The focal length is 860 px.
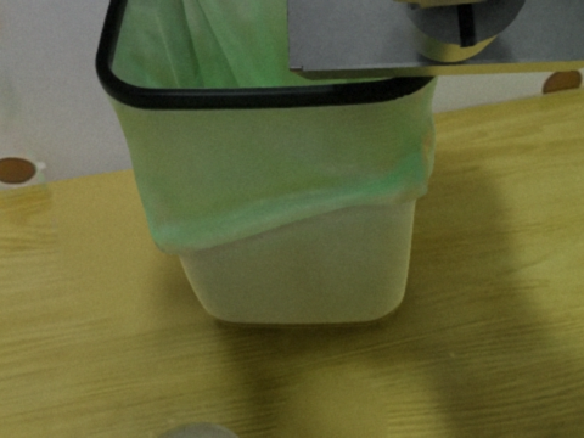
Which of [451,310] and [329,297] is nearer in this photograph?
[329,297]

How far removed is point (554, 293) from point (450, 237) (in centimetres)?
10.9

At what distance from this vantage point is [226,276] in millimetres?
665

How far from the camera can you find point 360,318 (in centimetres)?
70.1

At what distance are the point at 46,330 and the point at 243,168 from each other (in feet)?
1.076

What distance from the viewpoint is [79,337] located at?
0.775 m

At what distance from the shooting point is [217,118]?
525mm

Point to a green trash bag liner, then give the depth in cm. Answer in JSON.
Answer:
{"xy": [342, 159], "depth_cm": 54.4}

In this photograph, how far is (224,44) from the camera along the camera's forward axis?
0.683 meters

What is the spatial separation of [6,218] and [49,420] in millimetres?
252

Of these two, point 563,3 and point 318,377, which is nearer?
point 563,3

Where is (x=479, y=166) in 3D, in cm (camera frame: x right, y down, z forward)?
(19.0, -5.3, 86.3)

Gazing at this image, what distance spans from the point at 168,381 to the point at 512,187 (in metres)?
0.379

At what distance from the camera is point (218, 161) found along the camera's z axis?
0.552m

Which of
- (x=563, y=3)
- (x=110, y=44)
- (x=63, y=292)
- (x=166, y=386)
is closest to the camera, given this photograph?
(x=563, y=3)

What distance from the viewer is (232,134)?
0.533m

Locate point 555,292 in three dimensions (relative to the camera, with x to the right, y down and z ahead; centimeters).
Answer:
(23.2, 6.5, 75.1)

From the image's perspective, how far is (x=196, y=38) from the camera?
0.682m
